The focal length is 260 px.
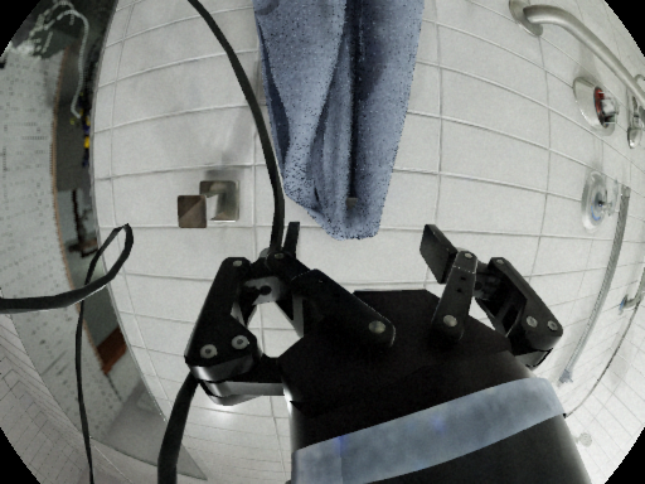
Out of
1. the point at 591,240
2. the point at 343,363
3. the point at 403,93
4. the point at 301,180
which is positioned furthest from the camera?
the point at 591,240

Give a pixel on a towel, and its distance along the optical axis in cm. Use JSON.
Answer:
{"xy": [305, 47], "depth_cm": 15.1}

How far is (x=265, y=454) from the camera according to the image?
456 millimetres

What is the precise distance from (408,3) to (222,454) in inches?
34.29

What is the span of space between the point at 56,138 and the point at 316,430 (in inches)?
21.33

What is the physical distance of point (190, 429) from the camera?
428mm

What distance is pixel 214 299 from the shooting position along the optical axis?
0.284ft

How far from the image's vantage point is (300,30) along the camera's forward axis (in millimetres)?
147

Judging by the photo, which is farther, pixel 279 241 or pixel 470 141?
pixel 470 141

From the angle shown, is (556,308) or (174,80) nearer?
(174,80)

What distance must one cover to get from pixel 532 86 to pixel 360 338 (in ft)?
1.538

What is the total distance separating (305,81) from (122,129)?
0.946 ft

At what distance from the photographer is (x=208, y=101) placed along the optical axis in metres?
0.261

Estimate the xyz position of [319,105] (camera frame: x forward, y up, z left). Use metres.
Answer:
(0.177, 0.104, 0.002)

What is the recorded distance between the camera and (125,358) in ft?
1.176

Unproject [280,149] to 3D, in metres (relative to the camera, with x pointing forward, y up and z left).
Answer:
(0.254, 0.097, 0.044)

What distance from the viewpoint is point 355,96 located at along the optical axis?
0.669ft

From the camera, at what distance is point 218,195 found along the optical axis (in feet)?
0.842
